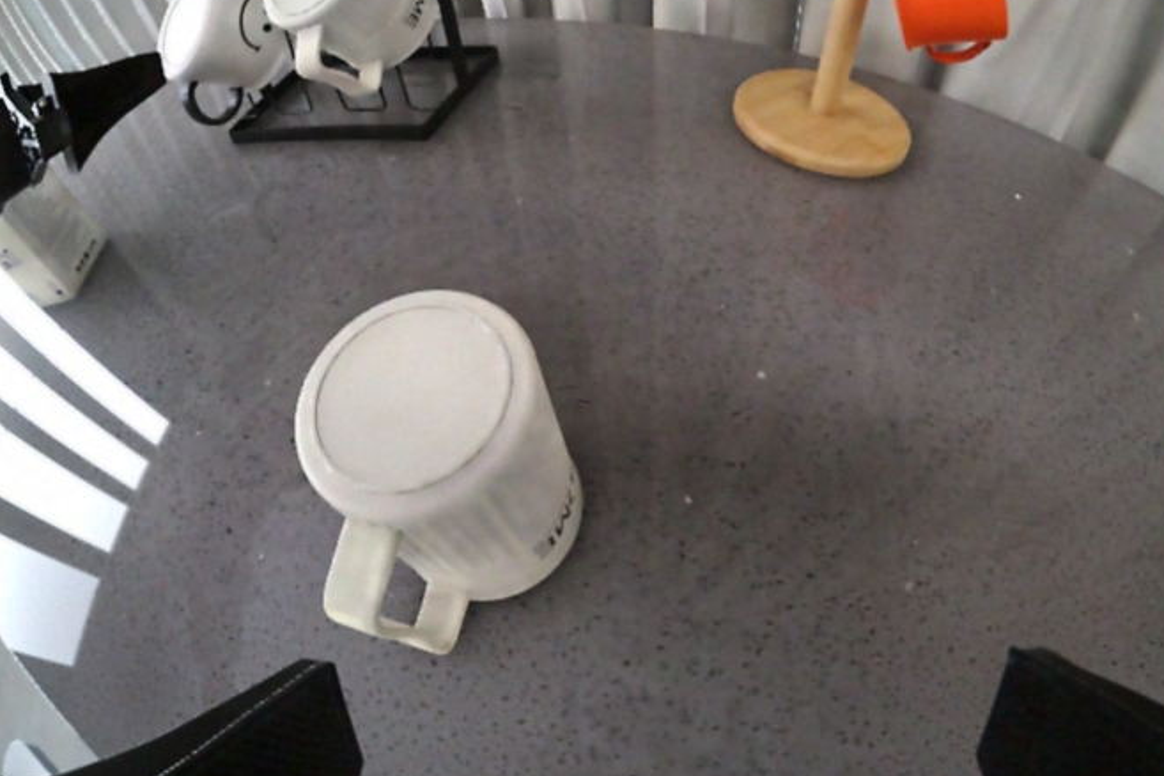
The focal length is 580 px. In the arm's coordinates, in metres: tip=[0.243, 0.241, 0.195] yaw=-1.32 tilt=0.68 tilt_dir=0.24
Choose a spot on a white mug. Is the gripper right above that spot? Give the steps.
White mug: at (433, 429)
Where the gripper would land: (656, 712)
Gap right in the picture ≈ -0.061 m
Gap up in the picture ≈ 0.070 m
Picture right, in the arm's axes = (cos(yaw), sin(yaw)) = (cos(-1.32), sin(-1.32)) = (0.248, -0.969)
Picture up, in the arm's axes = (-sin(yaw), cos(yaw)) = (0.969, 0.248)
Move = gap right × picture right + gap up × picture up = -0.061 × (0.248, -0.969) + 0.070 × (0.969, 0.248) = (0.053, 0.076) m
New position = tip + move = (0.243, 0.241) + (0.053, 0.076) = (0.296, 0.317) m
Length of the move = √(0.053² + 0.076²) = 0.093 m
Lined up (within 0.02 m)? 0.093 ≥ 0.02, so no
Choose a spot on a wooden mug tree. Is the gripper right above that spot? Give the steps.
Wooden mug tree: at (787, 121)
Where the gripper would land: (656, 712)
Gap right in the picture ≈ 0.089 m
Gap up in the picture ≈ 0.349 m
Picture right, in the arm's axes = (cos(yaw), sin(yaw)) = (cos(-1.32), sin(-1.32)) = (0.248, -0.969)
Picture up, in the arm's axes = (-sin(yaw), cos(yaw)) = (0.969, 0.248)
Move = gap right × picture right + gap up × picture up = 0.089 × (0.248, -0.969) + 0.349 × (0.969, 0.248) = (0.360, 0.000) m
New position = tip + move = (0.243, 0.241) + (0.360, 0.000) = (0.603, 0.241) m
Length of the move = √(0.360² + 0.000²) = 0.360 m
Lined up (within 0.02 m)? 0.360 ≥ 0.02, so no
